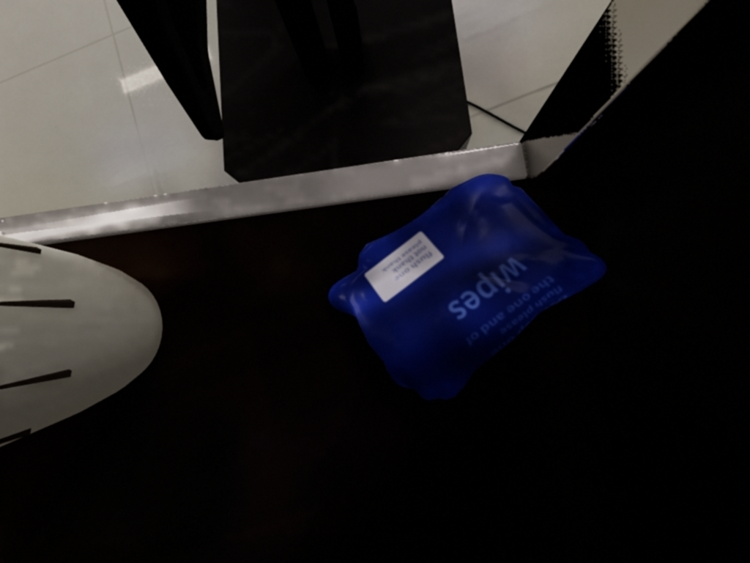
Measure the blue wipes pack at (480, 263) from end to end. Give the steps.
Physical size ≈ 9.8 cm
Endpoints: (373, 350), (544, 212)
Size in the image = √((544 - 373)² + (350 - 212)²) = 220 px
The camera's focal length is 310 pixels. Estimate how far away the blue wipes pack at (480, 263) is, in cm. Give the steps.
Depth = focal length × physical size / size in the image = 310 × 9.8 / 220 = 13.8 cm
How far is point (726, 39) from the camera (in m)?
0.074
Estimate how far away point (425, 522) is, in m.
0.144
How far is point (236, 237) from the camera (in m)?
0.169
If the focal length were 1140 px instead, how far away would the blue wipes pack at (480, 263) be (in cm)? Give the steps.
Depth = focal length × physical size / size in the image = 1140 × 9.8 / 220 = 50.8 cm
